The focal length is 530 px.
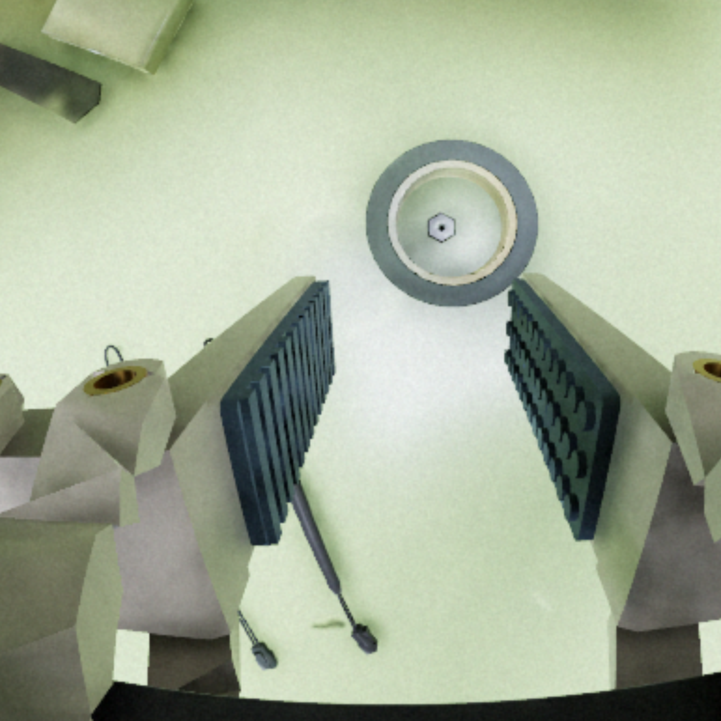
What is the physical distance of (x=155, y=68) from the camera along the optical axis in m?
0.184

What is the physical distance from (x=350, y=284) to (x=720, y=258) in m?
0.148

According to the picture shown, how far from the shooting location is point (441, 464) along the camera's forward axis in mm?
202

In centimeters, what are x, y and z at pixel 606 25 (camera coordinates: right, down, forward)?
(9.0, -13.8, 16.6)

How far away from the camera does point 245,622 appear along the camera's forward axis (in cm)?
22.0

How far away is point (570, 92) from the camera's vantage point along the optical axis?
0.568ft

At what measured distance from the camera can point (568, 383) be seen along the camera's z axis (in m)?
0.057

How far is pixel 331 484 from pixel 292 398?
146mm

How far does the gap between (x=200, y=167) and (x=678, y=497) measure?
201mm

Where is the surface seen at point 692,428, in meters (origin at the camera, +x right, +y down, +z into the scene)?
(0.023, 0.004, 0.031)

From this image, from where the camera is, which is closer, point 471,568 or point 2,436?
point 2,436

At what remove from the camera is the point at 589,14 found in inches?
6.53

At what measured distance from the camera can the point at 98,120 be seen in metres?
0.194

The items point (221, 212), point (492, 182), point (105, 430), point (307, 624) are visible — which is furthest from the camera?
point (307, 624)

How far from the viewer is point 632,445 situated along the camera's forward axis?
0.143 feet

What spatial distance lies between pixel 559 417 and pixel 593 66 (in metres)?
0.177

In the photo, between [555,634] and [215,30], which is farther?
[555,634]
